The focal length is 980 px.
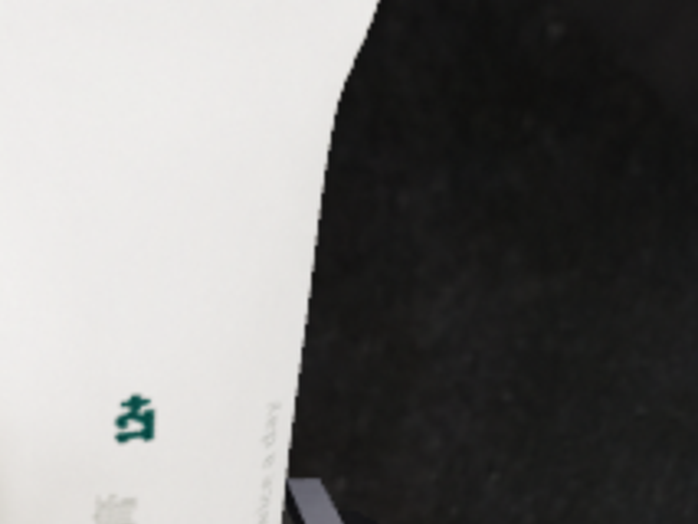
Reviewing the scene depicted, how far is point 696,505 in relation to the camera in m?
0.269

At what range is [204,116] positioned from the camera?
102 millimetres

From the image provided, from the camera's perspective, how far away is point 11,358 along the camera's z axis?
9.9cm

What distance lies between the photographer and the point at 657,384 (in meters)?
0.253

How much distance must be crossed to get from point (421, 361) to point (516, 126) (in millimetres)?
59

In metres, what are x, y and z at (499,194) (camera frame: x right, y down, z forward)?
(0.032, -0.015, 0.225)

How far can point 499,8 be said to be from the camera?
0.209 m

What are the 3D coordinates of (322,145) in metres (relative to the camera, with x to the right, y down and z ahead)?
(-0.003, -0.014, 0.115)

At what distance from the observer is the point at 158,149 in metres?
0.100

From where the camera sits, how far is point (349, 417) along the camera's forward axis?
0.789 feet

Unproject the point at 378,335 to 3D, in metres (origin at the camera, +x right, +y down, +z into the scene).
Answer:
(0.006, 0.017, 0.233)

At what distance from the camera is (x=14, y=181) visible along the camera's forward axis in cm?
9.4

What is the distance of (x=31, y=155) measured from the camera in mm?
94
